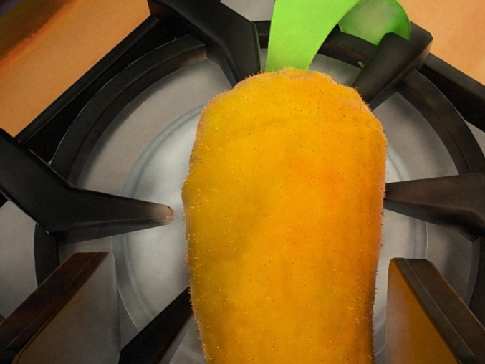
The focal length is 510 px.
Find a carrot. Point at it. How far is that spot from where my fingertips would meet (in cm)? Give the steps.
Where the fingertips would meet: pixel (253, 297), depth ≈ 9.8 cm
Carrot: pixel (265, 309), depth ≈ 8.2 cm
Forward = object depth - fingertip depth = 8.2 - 9.8 = -1.6 cm
Right of the fingertips ≈ 0.3 cm
Down from the fingertips ≈ -0.2 cm
Total distance = sqrt(forward^2 + right^2 + down^2) = sqrt((-1.6)^2 + 0.3^2 + (-0.2)^2) = 1.6 cm
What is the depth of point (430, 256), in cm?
13.7
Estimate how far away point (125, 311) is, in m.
0.131
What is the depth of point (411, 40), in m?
0.137
